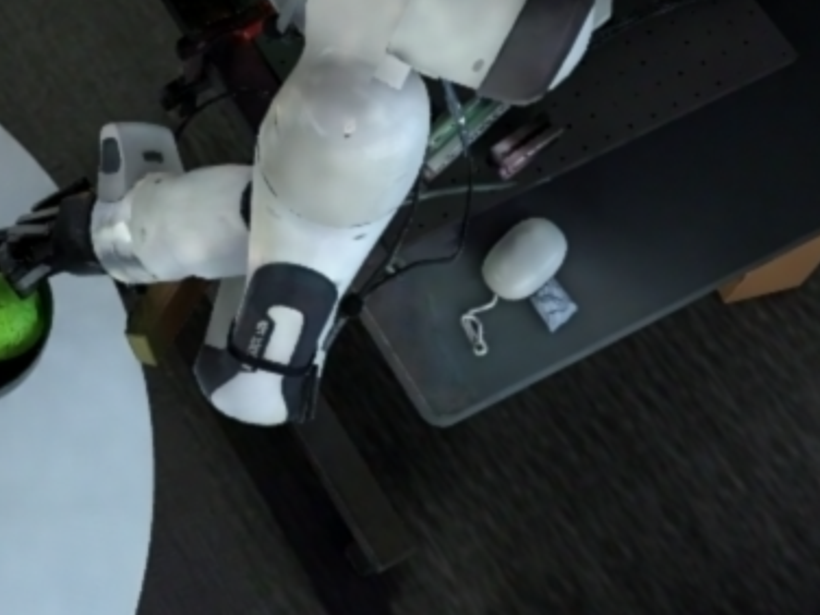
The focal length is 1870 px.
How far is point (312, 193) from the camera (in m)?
1.22
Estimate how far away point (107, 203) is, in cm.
150.0
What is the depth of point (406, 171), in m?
1.21
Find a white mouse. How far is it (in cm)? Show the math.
Pixel: (502, 269)
Endpoints: (464, 328), (554, 224)
Size in the image = √((554 - 464)² + (328 - 224)²) = 138 px
Real size ≈ 12.6 cm
Distance from the camera = focal length × real size / size in the image = 1870 × 12.6 / 138 = 170.7 cm
